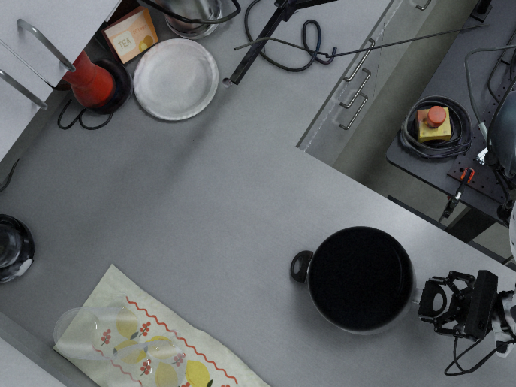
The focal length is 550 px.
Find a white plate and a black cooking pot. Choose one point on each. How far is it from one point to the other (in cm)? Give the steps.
White plate: pixel (173, 80), depth ~ 151.3 cm
Black cooking pot: pixel (380, 276), depth ~ 119.1 cm
Gap in the image plane ~ 72.3 cm
Depth gap = 151.3 - 119.1 = 32.2 cm
Total distance = sqrt(gap in the image plane**2 + depth gap**2) = sqrt(72.3**2 + 32.2**2) = 79.1 cm
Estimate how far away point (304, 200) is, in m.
1.413
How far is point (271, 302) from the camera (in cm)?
136.5
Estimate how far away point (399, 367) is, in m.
1.307
